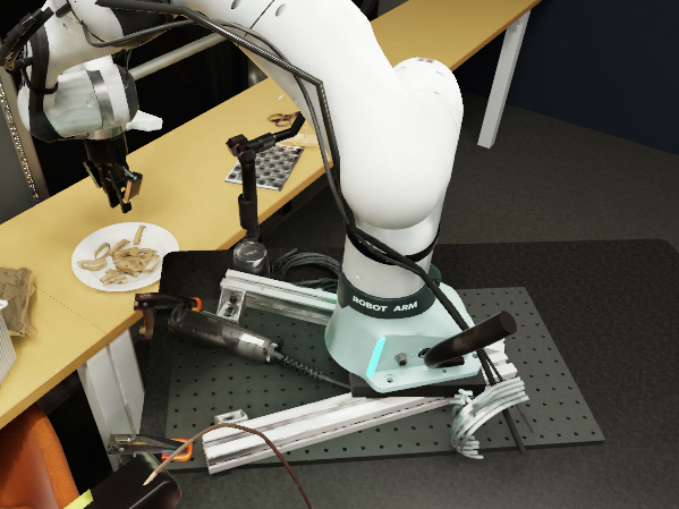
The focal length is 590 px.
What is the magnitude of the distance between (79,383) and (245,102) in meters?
1.06

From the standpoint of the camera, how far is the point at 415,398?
82.1 centimetres

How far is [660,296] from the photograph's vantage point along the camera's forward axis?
1100mm

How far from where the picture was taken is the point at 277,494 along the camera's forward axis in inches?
29.61

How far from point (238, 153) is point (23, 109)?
33.5 centimetres

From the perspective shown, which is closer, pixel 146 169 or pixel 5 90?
pixel 5 90

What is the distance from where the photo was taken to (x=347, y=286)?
29.47 inches

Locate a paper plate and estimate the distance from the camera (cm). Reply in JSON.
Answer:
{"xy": [107, 235], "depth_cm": 131.0}

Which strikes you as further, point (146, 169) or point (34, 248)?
point (146, 169)

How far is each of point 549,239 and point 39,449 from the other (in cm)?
221.8

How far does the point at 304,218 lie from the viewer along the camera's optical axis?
2.65m

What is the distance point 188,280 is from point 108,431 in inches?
18.84

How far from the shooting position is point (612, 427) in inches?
34.54

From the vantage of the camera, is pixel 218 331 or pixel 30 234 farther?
pixel 30 234

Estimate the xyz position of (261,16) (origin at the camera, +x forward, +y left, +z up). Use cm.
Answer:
(54.5, 7.3, 22.2)

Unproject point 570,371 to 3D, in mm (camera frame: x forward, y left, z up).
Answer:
(950, -363, -184)

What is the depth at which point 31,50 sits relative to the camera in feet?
2.51

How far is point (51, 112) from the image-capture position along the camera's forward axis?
872 millimetres
